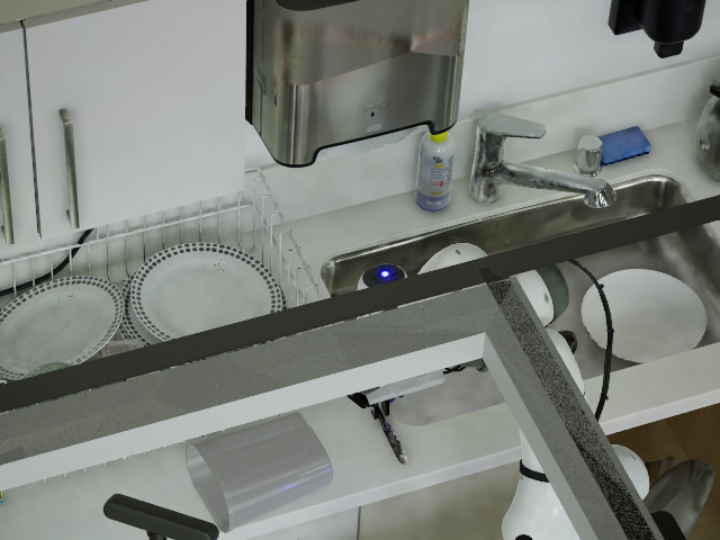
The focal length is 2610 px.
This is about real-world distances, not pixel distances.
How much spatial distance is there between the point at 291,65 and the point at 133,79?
383mm

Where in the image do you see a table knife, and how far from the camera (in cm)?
(384, 424), 447.2 cm

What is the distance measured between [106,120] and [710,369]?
4.117 feet

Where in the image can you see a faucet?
(493,170)

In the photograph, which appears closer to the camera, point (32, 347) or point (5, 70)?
point (5, 70)

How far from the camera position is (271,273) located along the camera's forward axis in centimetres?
461.0

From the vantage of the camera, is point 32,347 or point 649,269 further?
point 649,269

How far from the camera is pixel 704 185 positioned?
4.91 meters

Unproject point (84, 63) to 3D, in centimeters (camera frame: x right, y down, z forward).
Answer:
(-40.7, -30.6, 387.0)

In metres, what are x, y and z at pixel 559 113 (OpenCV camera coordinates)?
(0.372, -0.292, 4.869)

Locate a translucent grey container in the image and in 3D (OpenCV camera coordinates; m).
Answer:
[253,466], at (-0.175, 0.324, 4.309)

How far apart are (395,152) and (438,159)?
0.298 feet

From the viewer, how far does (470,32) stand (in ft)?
15.21

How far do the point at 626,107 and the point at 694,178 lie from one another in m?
0.19

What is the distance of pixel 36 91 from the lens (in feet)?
12.71

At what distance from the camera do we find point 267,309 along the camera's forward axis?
4557 millimetres

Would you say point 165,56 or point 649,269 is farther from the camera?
point 649,269

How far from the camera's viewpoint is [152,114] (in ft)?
13.13

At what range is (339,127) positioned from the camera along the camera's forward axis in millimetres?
4369

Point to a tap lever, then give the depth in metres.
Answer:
(488, 127), 4.732 metres

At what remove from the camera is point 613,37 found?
4791 millimetres
